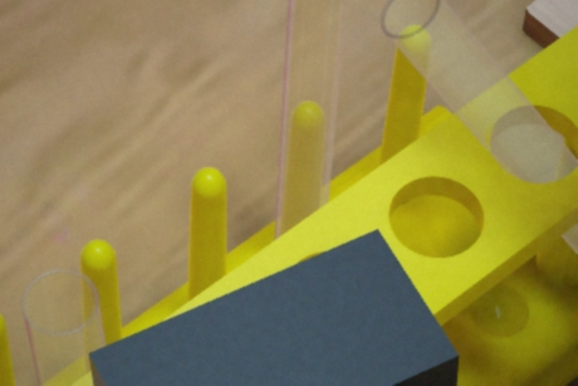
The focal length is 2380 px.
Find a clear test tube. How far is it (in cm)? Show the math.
Location: (485, 104)
Edge pixels: (451, 109), (501, 68)
Size in pixels = √((501 − 451)² + (109 − 68)²) = 65 px
Real size ≈ 1.5 cm
Depth = focal length × real size ÷ size in pixels = 2380 × 1.5 ÷ 65 = 54.9 cm
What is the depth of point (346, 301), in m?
0.31
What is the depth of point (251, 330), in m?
0.31
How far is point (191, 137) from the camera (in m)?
0.67
